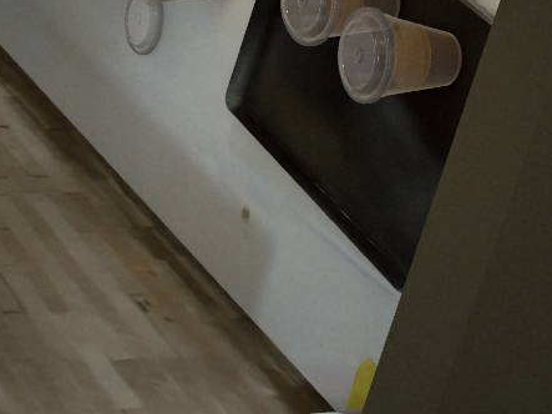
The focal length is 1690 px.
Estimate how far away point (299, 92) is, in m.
1.912
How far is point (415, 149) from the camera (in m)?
1.735
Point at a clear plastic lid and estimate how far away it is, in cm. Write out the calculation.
Position in the image: (373, 40)
Endpoints: (366, 7), (366, 103)
Span in pixels = 103 - 7 = 96 px
Physical span: about 9.3 cm
Depth = focal length * physical span / span in pixels = 1690 * 9.3 / 96 = 163.7 cm
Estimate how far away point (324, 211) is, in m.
1.838
